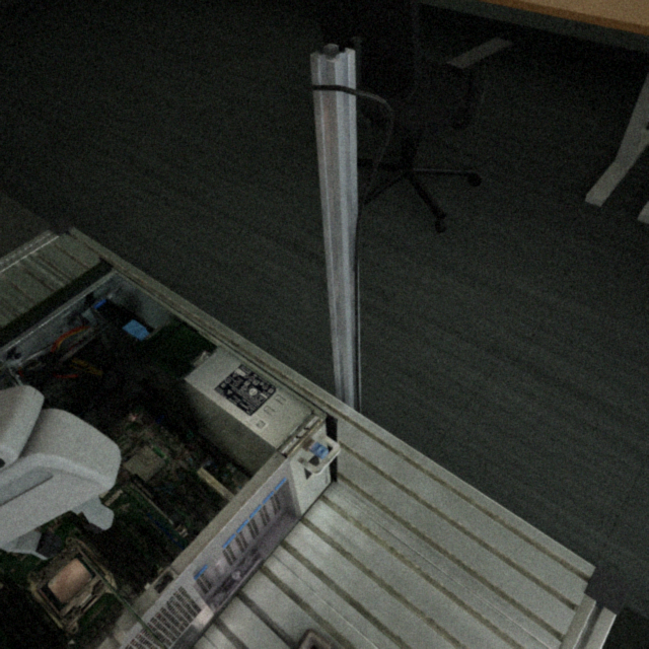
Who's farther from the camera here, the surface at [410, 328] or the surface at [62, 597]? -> The surface at [410, 328].
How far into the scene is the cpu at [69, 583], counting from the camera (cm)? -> 68.0 cm.
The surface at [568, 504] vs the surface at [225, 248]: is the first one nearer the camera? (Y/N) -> Y.
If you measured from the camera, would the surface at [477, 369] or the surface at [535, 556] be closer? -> The surface at [535, 556].
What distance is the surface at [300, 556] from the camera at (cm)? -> 72.7 cm.
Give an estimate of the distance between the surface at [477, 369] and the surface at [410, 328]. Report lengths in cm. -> 27.9 cm.
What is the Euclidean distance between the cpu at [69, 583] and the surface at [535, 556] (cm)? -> 57.6 cm.
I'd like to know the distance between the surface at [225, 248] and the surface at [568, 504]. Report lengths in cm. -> 157.1 cm.
